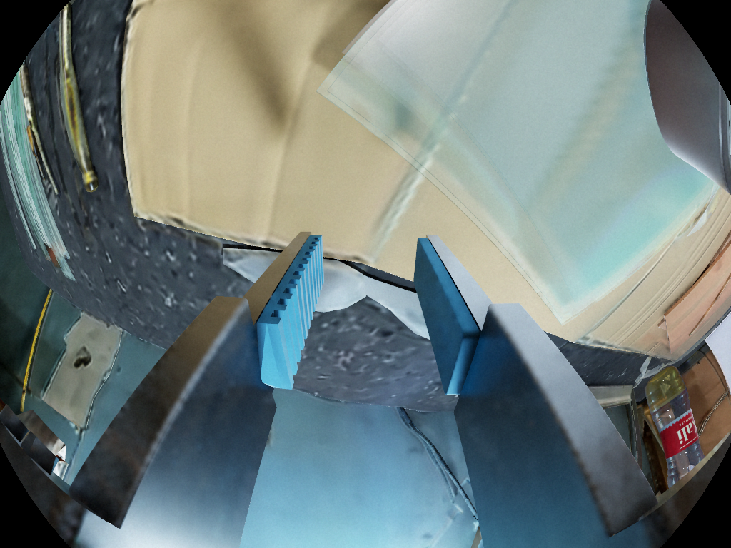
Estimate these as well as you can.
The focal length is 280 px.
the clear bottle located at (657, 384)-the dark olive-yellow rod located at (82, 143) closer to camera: the dark olive-yellow rod
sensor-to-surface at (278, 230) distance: 13.0 cm
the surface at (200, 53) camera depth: 7.1 cm
